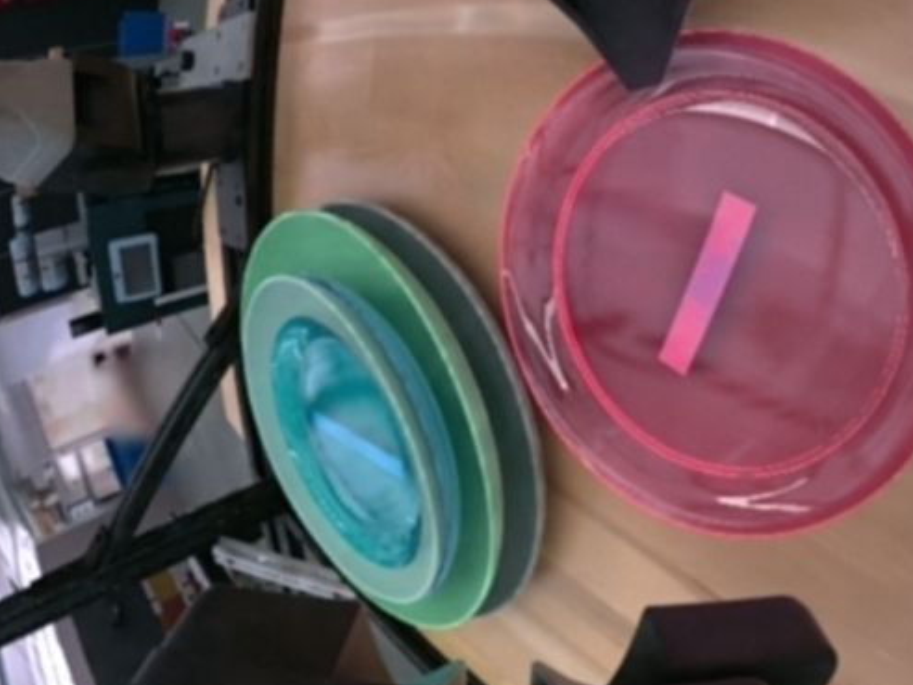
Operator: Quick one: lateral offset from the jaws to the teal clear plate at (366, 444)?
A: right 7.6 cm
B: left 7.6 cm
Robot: B
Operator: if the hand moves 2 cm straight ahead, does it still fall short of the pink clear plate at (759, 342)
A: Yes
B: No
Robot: A
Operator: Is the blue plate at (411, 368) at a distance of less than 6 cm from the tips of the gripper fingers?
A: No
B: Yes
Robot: A
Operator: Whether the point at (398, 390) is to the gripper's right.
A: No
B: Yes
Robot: A
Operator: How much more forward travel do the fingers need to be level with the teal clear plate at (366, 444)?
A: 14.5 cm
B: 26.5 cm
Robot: A
